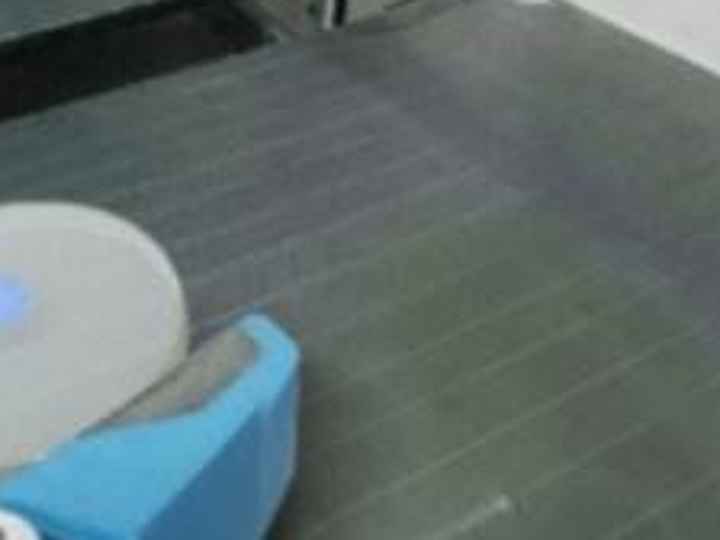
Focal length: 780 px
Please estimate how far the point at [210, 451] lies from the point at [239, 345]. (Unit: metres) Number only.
0.046
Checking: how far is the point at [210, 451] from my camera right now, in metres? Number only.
0.119
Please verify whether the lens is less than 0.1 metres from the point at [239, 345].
nope
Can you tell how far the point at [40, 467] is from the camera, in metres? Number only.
0.109
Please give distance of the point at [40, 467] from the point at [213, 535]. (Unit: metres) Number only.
0.029
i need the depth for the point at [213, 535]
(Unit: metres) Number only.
0.120
